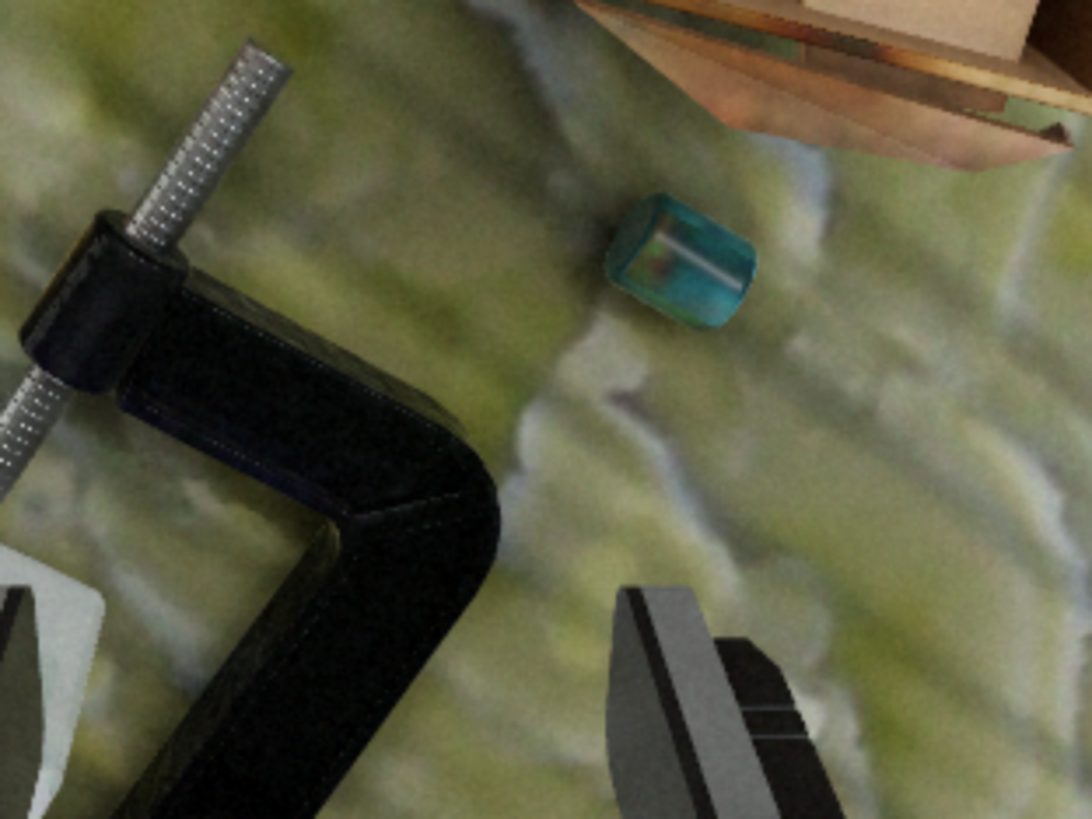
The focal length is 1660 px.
1. Report the depth value at the teal toy block at pixel (698, 288).
~381 mm
2. Actual length of the teal toy block at pixel (698, 288), please.
~34 mm
3. Would you mind estimating how wide the teal toy block at pixel (698, 288) is?
~24 mm
